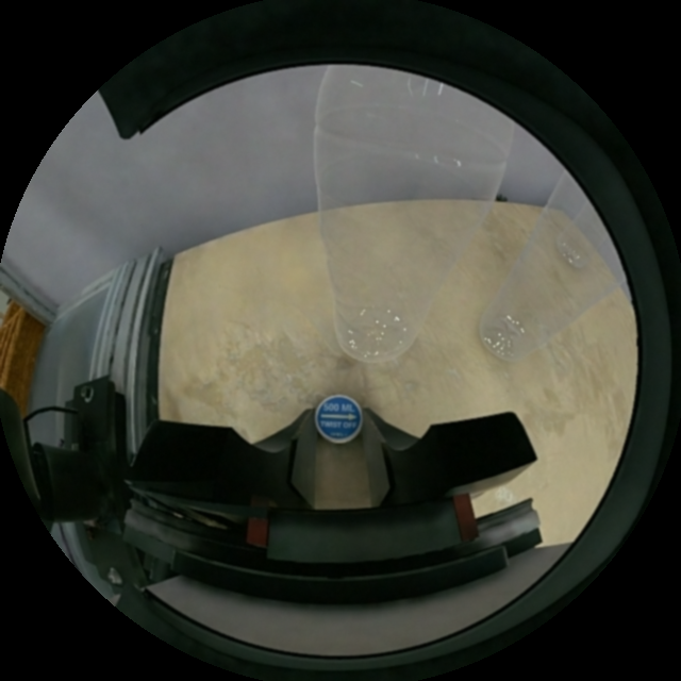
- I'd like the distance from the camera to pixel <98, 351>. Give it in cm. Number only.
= 18
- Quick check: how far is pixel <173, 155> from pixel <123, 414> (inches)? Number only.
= 10
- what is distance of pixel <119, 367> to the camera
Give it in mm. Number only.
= 172
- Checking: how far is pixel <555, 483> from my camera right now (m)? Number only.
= 0.12
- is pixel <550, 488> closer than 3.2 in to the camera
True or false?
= false
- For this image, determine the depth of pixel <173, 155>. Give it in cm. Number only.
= 16
